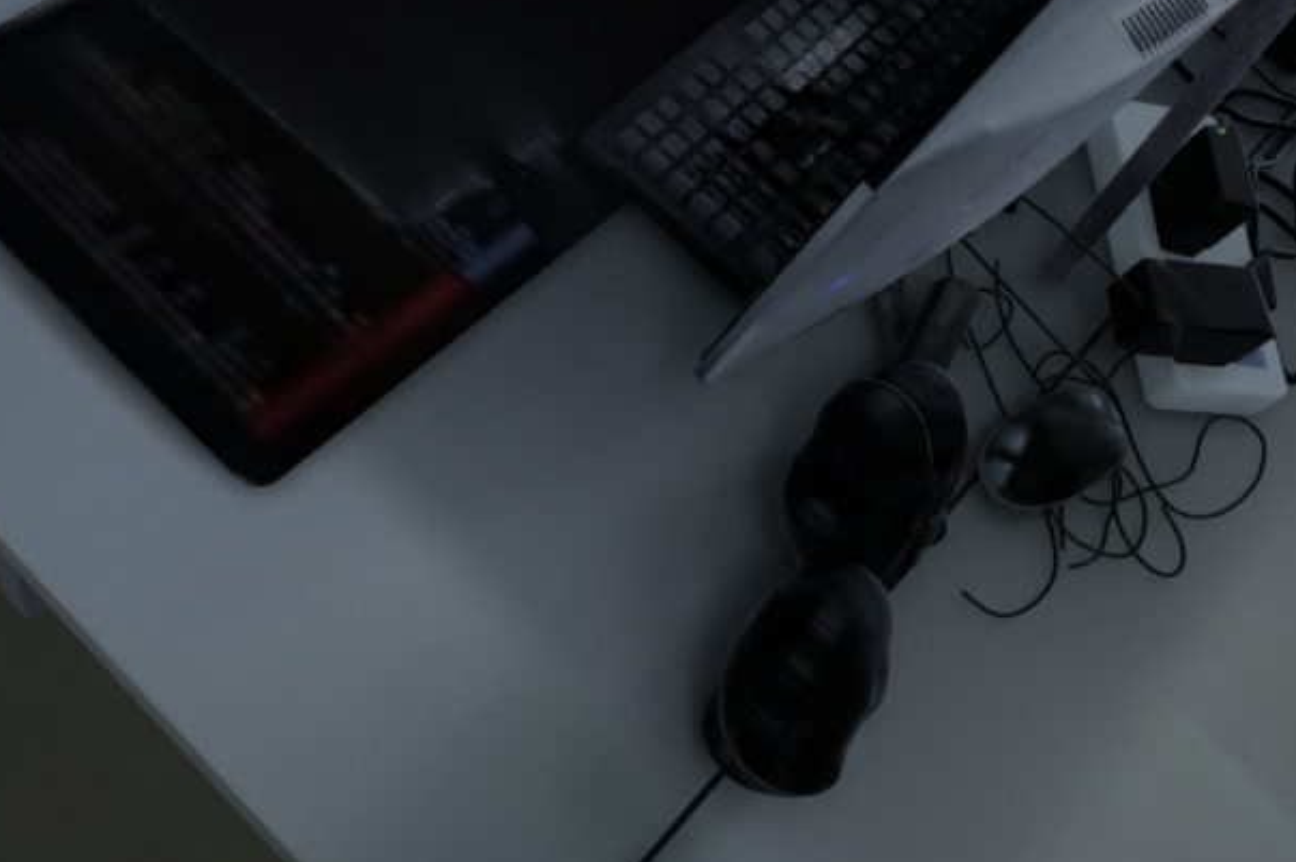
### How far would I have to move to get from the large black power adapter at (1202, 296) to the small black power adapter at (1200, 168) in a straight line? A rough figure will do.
4 inches.

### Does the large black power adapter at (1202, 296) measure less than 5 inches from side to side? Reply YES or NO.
YES.

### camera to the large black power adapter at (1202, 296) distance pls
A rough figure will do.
28 inches.

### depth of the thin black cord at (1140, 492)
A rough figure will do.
29 inches.

